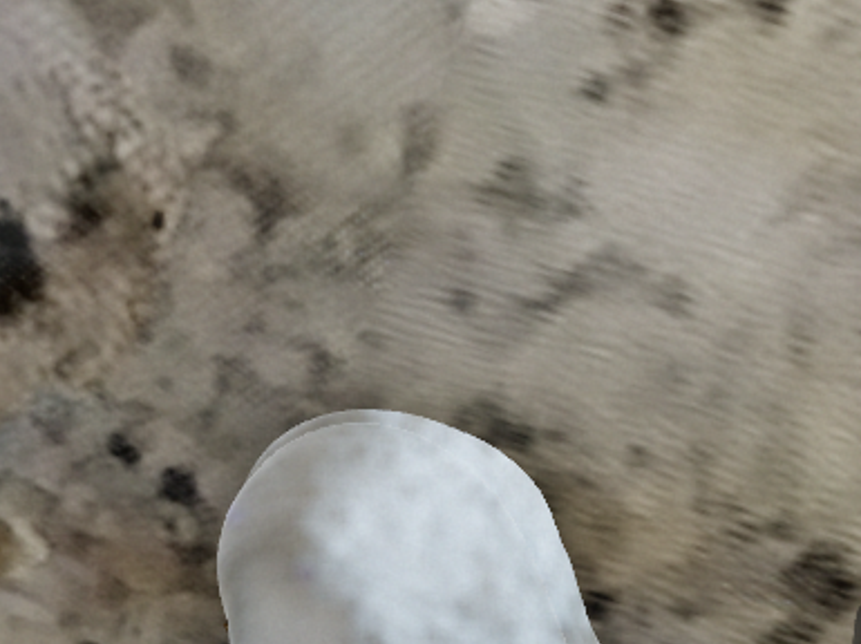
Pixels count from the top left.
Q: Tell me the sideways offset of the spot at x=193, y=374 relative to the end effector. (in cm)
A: 2.4cm left
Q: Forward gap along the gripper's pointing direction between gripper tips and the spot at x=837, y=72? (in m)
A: roughly 0.013m
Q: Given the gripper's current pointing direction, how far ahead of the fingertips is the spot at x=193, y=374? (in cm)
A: roughly 1.3cm
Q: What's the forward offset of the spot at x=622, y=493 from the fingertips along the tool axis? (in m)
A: roughly 0.012m
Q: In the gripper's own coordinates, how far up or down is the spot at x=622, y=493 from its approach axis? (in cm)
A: 1.0cm up
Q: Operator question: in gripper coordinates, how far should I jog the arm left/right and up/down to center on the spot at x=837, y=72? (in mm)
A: 46mm right; 57mm up
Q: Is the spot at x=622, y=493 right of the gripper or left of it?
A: right
